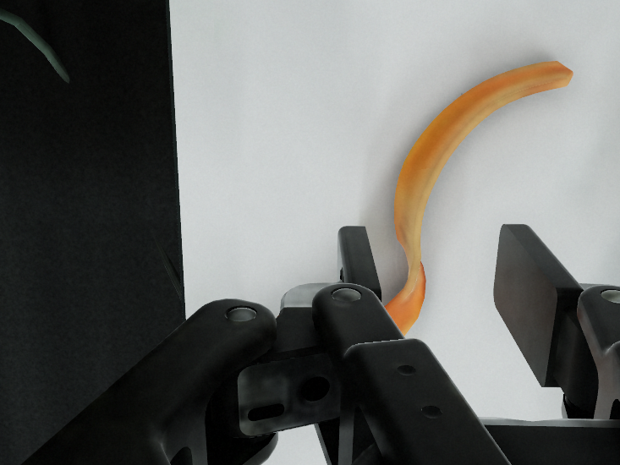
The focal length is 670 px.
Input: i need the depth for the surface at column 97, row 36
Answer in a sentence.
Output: From where the picture was taken, the surface at column 97, row 36 is about 0.847m away.
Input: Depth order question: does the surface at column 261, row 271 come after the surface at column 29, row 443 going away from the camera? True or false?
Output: false
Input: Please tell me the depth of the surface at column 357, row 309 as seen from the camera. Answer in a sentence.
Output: In camera coordinates, the surface at column 357, row 309 has a depth of 0.115m.
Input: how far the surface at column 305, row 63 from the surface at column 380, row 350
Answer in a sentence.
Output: The straight-line distance between the surface at column 305, row 63 and the surface at column 380, row 350 is 0.116m.
